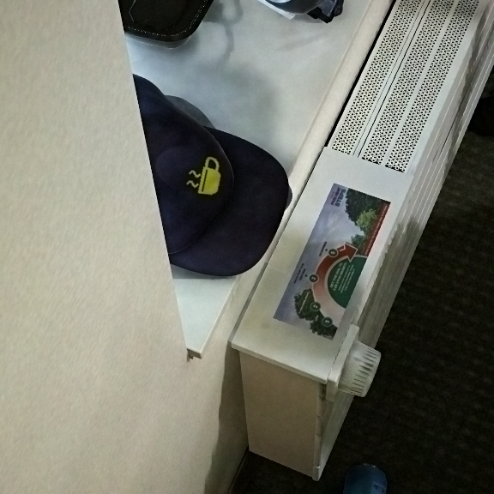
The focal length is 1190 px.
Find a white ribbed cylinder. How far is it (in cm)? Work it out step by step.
Pixel: (363, 354)
Opposite edges: (350, 393), (368, 346)
Size in pixels = √((368 - 350)² + (393 - 346)²) = 50 px
Actual size ≈ 6.1 cm
Depth = focal length · actual size / size in pixels = 1190 · 6.1 / 50 = 145.2 cm
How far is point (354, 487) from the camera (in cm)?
188.5
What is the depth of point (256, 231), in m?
1.256
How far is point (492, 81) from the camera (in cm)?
229.7
